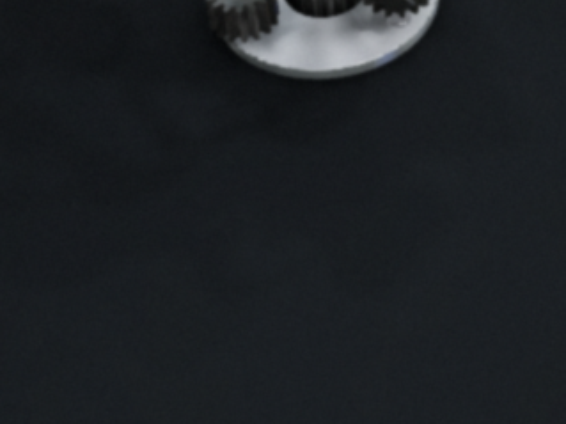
- the surface at <15, 155> ↔ the surface at <357, 139> distance: 0.20 m
- depth to the surface at <141, 47>: 0.87 m
- the surface at <15, 155> distance from lens: 0.83 m
